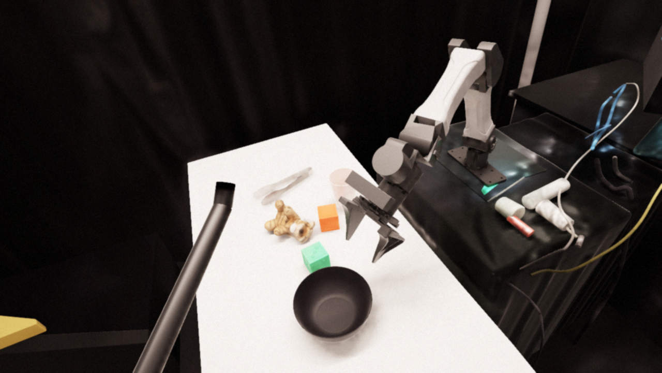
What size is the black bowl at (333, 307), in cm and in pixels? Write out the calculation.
Real size ~ 16.9 cm
Edges: (305, 331), (361, 275)
Apparent size = sqrt((361 - 305)**2 + (331 - 275)**2) = 79 px
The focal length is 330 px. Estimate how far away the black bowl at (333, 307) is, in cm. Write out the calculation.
Distance = focal length * real size / apparent size = 330 * 16.9 / 79 = 70.6 cm
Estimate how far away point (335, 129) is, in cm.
171.8
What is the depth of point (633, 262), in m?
1.31
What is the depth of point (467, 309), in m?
0.74
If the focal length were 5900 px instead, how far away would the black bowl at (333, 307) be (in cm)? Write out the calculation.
Distance = focal length * real size / apparent size = 5900 * 16.9 / 79 = 1262.2 cm
